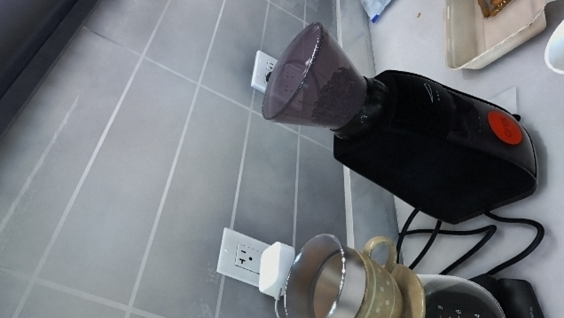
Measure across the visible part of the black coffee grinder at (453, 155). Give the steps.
True size ≈ 24.3 cm
Edges: (363, 100), (524, 198)
Apparent size = sqrt((524 - 363)^2 + (198 - 100)^2) = 188 px
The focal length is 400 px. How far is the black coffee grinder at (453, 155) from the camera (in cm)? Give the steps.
Distance from the camera = focal length * true size / apparent size = 400 * 24.3 / 188 = 51.7 cm
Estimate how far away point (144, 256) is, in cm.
47.5
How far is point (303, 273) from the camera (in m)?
0.483
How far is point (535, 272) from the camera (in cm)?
46.4
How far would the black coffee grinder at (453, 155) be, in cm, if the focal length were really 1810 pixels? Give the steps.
Distance from the camera = focal length * true size / apparent size = 1810 * 24.3 / 188 = 234.0 cm
